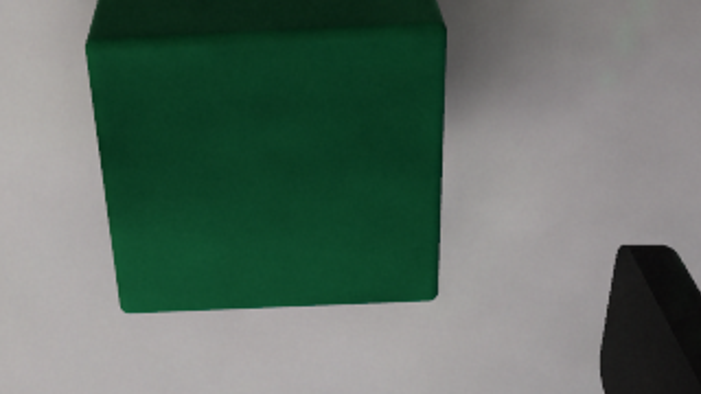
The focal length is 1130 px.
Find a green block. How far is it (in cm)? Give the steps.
Location: (272, 117)
Edges: (94, 115), (444, 101)
Size in pixels = sqrt((444 - 94)^2 + (115 - 101)^2) = 350 px
Physical size ≈ 4.9 cm
Distance = focal length * physical size / size in pixels = 1130 * 4.9 / 350 = 15.8 cm
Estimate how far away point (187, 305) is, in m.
0.176
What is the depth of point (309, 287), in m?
0.175
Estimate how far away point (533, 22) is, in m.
0.211
